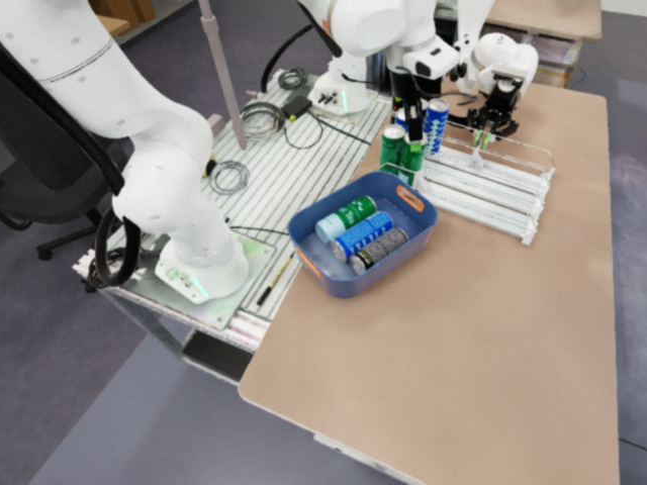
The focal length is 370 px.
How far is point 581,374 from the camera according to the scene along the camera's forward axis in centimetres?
61.0

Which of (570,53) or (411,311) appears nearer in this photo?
(411,311)

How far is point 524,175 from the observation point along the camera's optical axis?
2.948 ft

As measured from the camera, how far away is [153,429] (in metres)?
1.442

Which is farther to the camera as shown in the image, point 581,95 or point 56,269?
point 56,269

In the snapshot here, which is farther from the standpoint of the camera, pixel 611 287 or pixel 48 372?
pixel 48 372

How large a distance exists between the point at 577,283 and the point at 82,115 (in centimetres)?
90.2

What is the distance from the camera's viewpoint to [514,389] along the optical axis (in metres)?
0.602

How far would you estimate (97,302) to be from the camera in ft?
5.909

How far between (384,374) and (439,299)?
187 mm

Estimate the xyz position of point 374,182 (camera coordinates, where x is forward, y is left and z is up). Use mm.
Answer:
(840, -120, 138)

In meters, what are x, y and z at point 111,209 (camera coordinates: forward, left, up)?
(0.907, 0.500, 0.078)

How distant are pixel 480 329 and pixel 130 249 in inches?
24.29

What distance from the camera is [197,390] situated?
59.89 inches

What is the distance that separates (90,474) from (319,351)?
4.107ft

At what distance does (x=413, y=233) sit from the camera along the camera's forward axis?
0.803 metres

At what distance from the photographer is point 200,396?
150.6 cm

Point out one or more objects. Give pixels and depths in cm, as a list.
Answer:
- white beverage can dispenser (470, 187): 88.2 cm
- blue bin (315, 254): 78.5 cm
- blue beverage can (441, 113): 85.9 cm
